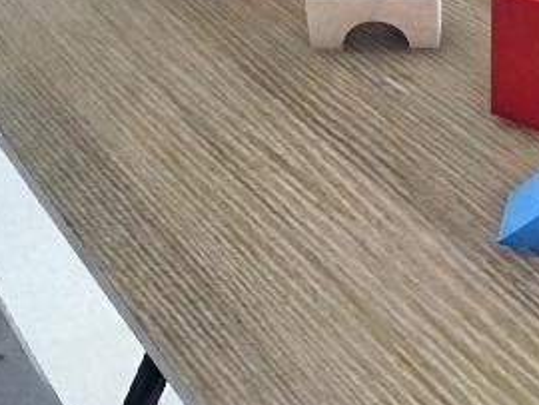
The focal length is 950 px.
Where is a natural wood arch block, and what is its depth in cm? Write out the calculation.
Location: (340, 0)
Opposite edges: (305, 8), (440, 5)
Apparent size = √((440 - 305)² + (8 - 5)²) = 135 px
Actual size ≈ 6.3 cm
Depth = focal length × actual size / apparent size = 950 × 6.3 / 135 = 44.3 cm
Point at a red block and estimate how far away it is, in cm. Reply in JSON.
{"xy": [526, 66], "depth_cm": 37.6}
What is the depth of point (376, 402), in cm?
29.0
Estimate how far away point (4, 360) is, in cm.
29.5
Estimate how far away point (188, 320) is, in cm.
32.1
